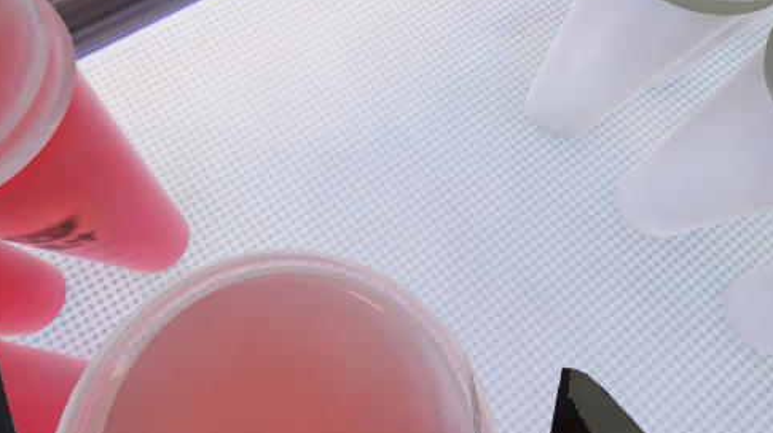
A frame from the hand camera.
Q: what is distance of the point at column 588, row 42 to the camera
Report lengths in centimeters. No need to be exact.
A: About 24 cm
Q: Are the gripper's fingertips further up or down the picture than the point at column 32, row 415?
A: Up
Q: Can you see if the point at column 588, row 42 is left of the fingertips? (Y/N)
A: N
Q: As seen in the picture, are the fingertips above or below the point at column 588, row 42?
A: Below
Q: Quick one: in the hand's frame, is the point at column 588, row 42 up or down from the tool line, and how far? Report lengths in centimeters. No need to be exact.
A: Up: 10 cm
